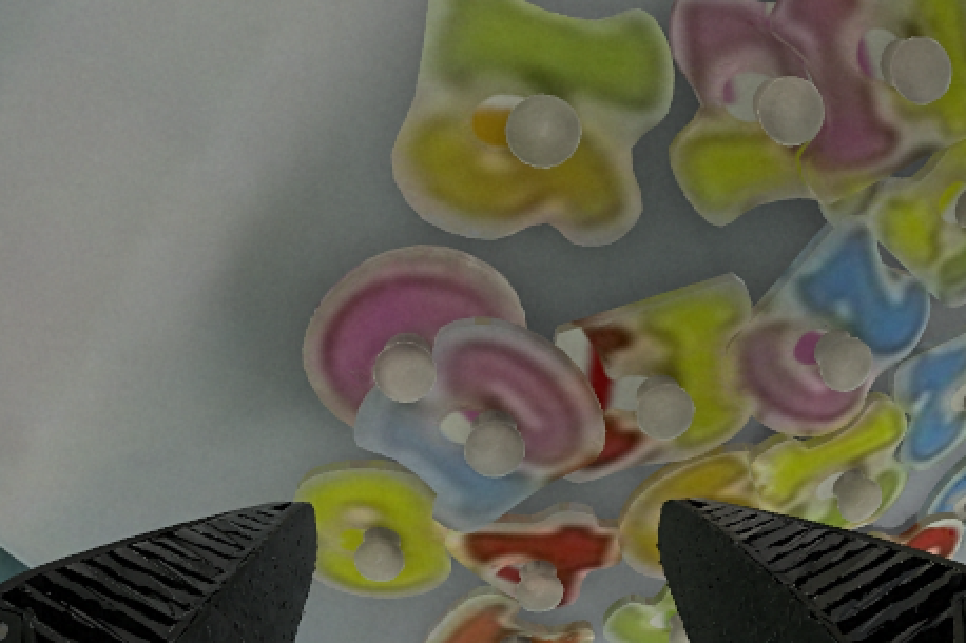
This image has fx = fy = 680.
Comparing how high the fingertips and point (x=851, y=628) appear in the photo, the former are higher.
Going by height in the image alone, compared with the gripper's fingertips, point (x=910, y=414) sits higher.
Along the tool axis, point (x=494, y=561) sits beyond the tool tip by 4.2 centimeters.
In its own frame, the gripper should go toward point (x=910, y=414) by 10.3 centimeters to the right and 0.5 centimeters up.
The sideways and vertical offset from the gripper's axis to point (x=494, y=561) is 0.4 centimeters to the right and 3.6 centimeters down.
